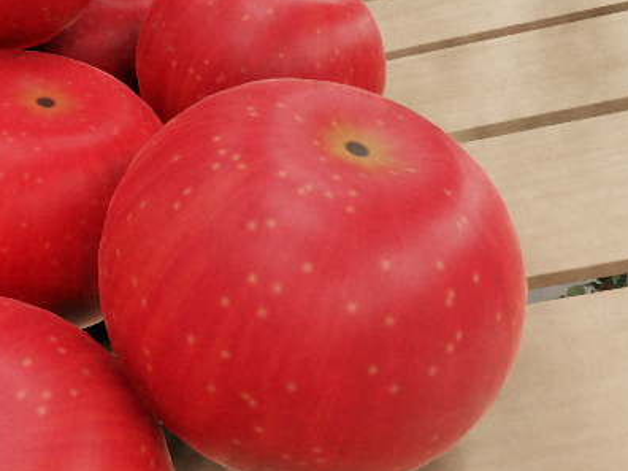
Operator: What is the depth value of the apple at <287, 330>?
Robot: 2.8 inches.
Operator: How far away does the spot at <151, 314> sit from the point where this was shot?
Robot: 3.0 inches.
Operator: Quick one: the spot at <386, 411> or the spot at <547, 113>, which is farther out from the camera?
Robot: The spot at <547, 113>.
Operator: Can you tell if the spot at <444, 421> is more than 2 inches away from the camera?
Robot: Yes.
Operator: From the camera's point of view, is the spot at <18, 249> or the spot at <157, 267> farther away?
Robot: The spot at <18, 249>.
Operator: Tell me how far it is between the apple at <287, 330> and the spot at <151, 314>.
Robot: 0.9 inches.
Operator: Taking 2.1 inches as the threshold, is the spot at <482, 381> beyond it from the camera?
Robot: Yes.
